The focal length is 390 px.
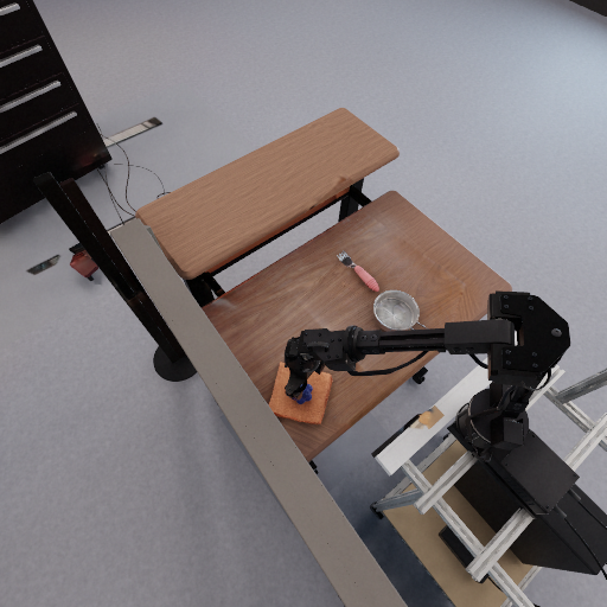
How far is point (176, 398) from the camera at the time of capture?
1395mm

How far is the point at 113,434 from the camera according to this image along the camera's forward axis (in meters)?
1.330

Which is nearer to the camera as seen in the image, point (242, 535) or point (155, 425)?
point (242, 535)

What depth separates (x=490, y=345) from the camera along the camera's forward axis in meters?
0.421

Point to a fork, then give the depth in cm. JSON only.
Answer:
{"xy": [372, 286], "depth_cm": 88.7}

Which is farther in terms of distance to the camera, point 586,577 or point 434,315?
point 586,577

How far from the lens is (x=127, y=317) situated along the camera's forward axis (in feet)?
5.095

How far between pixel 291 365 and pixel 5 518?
122.4 centimetres

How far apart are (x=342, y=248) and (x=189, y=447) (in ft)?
2.845

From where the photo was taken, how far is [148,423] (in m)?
1.350

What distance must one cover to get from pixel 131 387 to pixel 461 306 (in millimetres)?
1161

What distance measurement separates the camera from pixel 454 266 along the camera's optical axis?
935mm

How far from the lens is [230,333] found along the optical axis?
83.5 cm

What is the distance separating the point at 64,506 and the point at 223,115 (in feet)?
6.502

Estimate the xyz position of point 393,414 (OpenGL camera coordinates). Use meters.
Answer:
(0.319, -0.395, -1.383)

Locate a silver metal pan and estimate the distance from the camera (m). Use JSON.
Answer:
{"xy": [393, 307], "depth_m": 0.873}

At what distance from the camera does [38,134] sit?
156.9 cm

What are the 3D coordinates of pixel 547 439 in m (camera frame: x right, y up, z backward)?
(0.849, -0.473, -1.351)

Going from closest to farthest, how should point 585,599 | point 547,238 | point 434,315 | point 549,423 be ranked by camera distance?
1. point 434,315
2. point 585,599
3. point 549,423
4. point 547,238
